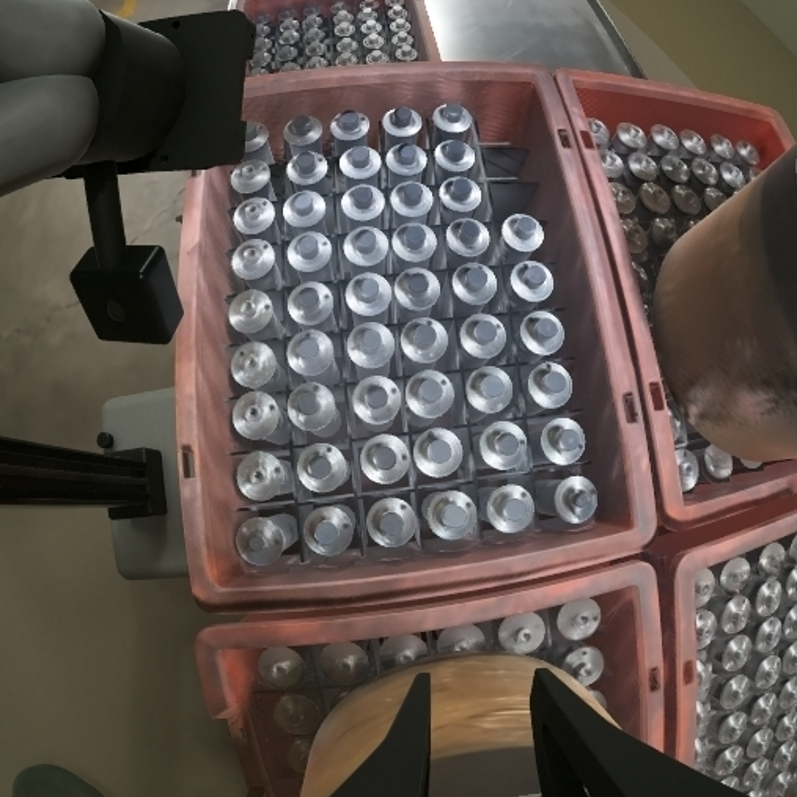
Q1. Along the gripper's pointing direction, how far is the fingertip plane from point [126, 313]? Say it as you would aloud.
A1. Nine centimetres.

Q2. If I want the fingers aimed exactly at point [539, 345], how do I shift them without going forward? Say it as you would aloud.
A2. Right by seven centimetres, up by six centimetres.

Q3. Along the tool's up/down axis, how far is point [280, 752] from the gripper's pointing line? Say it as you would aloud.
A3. Down by twenty-five centimetres.

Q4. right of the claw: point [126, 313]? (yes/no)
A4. No.

